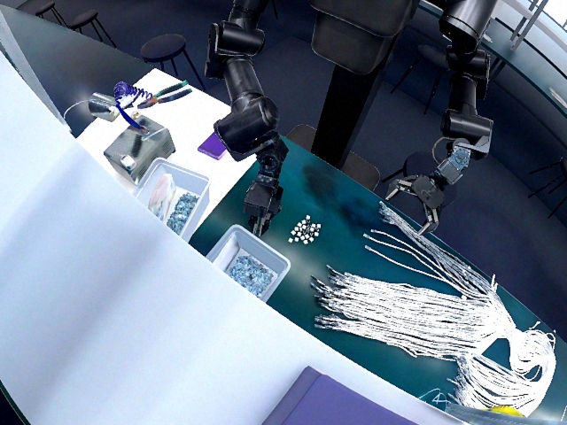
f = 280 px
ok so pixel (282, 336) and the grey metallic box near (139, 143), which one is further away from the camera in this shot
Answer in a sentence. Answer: Between the grey metallic box near (139, 143) and pixel (282, 336), the one that lies farther from the camera is the grey metallic box near (139, 143).
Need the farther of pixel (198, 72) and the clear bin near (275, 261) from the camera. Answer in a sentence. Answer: Seen from the camera, of pixel (198, 72) and the clear bin near (275, 261) the further one is pixel (198, 72).
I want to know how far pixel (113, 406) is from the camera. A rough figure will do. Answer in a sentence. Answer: The depth of pixel (113, 406) is 20 cm.
